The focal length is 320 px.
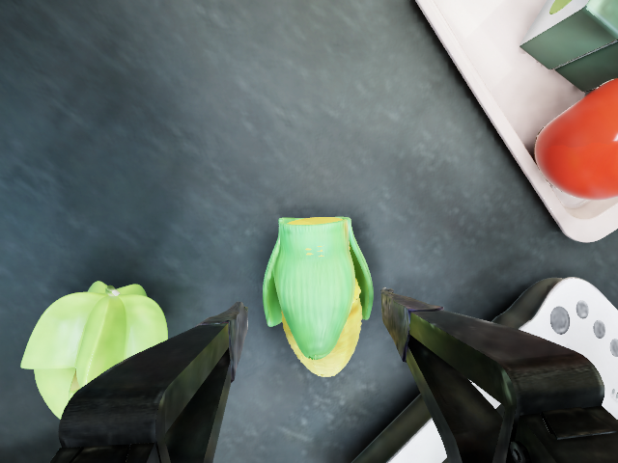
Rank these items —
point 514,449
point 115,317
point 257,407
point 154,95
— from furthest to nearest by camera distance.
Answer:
point 257,407 → point 154,95 → point 115,317 → point 514,449

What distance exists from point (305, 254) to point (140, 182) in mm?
92

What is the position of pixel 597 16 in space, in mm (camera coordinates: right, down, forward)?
(116, -87, 130)

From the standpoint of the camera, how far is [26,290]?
0.160m

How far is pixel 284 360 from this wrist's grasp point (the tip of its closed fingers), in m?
0.051

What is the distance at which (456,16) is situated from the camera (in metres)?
0.161

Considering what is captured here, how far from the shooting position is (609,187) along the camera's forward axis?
0.449ft

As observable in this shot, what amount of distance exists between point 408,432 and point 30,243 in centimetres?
20.7

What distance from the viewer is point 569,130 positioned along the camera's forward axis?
139 millimetres

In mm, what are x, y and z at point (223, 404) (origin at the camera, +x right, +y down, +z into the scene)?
(-30, 60, 112)

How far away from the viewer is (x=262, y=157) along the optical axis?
163 mm

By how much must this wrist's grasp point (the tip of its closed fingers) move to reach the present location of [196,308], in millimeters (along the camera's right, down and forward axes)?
(-62, 7, 22)

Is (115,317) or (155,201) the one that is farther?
(155,201)

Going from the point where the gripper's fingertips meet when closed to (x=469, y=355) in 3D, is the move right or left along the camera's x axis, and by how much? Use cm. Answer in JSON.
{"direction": "right", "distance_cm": 3.9}

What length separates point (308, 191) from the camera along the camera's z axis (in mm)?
167

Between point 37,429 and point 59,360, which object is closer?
point 59,360

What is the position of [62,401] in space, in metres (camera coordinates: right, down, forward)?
(-0.109, 0.076, 0.143)

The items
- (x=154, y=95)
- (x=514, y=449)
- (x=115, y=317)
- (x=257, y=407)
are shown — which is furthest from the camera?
(x=257, y=407)

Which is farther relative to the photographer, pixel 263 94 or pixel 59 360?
pixel 263 94

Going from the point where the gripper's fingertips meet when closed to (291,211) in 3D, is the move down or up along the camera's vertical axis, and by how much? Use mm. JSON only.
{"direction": "up", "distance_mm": 44}

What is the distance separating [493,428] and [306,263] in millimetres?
81

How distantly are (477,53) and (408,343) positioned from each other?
0.148m

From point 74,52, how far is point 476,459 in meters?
0.223

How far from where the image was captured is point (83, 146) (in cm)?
15.4

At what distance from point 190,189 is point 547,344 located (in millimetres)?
152

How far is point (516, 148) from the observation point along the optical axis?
16.1cm

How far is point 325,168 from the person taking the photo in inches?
6.55
